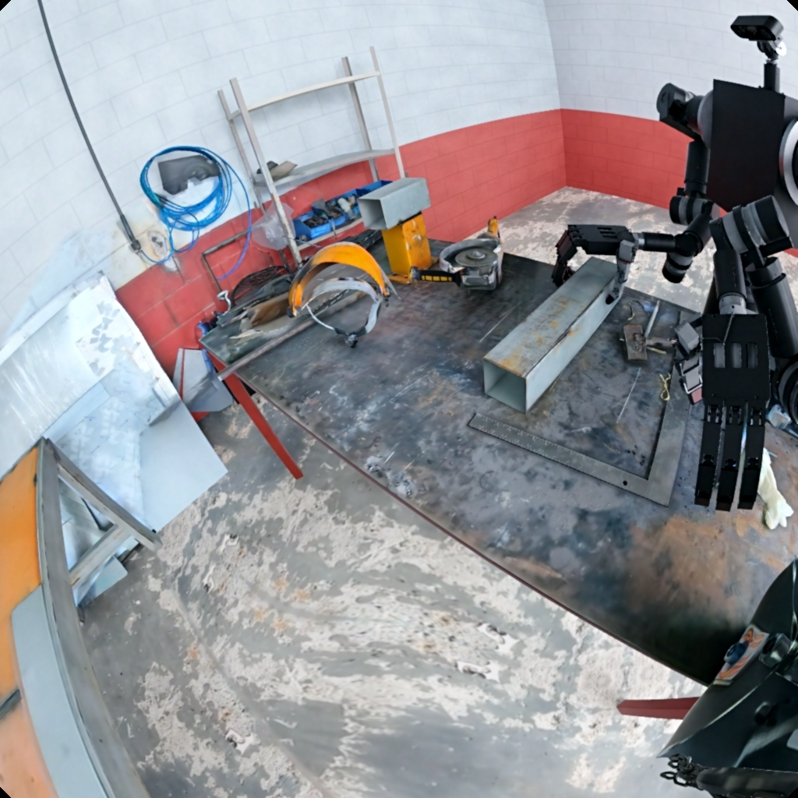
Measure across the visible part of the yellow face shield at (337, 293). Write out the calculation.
Actual size ≈ 24.5 cm
Endpoints: (305, 263), (373, 327)
Size in pixels = √((373 - 305)² + (327 - 263)²) = 93 px
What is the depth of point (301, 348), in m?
1.04
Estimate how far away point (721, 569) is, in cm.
41.7
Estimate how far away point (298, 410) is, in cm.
86.9
